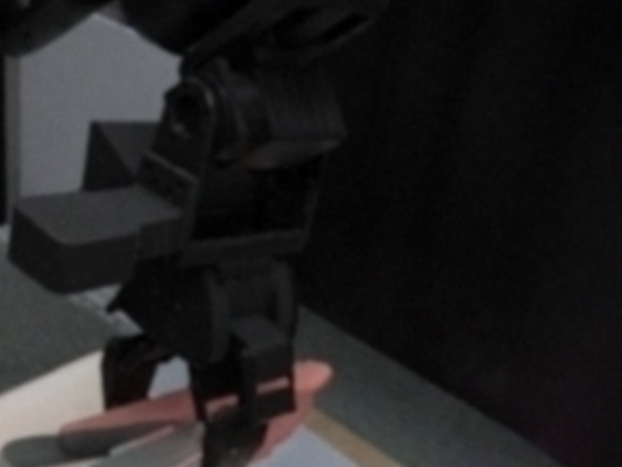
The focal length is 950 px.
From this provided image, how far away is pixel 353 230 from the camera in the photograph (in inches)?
72.09

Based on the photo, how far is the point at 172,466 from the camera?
500 millimetres

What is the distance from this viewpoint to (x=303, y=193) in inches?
20.90

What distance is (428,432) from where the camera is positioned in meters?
2.00

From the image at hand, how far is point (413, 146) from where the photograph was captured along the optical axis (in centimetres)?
169.8

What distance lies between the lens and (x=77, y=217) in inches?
16.72

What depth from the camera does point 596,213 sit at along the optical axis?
4.896ft

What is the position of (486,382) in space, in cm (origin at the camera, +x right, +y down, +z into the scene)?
(31.0, 26.6, 173.1)

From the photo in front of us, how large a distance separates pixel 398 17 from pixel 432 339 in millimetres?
575

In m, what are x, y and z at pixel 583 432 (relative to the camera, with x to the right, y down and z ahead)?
(0.452, 0.334, 1.635)

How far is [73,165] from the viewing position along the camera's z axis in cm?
217.8

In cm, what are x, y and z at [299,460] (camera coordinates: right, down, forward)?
(-1.1, 22.3, 93.0)

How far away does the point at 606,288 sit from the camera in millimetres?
1527
